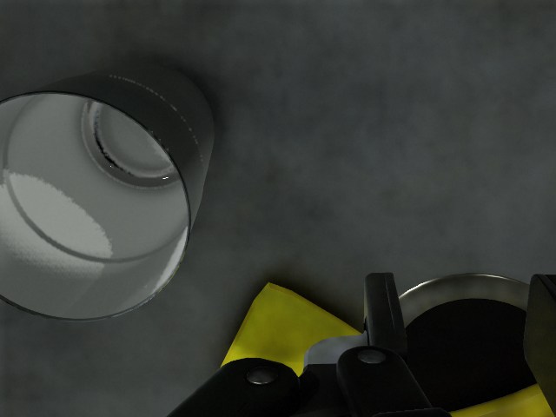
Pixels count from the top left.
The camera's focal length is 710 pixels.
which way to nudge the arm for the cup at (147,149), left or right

Left.

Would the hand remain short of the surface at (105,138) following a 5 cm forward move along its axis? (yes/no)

Yes.

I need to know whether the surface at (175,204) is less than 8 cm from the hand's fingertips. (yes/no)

No.

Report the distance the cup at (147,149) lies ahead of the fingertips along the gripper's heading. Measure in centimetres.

Roughly 13.3 cm.

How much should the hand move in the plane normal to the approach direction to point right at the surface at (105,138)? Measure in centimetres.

11.9 cm to the left, 1.2 cm up.

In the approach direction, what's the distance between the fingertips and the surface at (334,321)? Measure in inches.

Roughly 5.0 in.

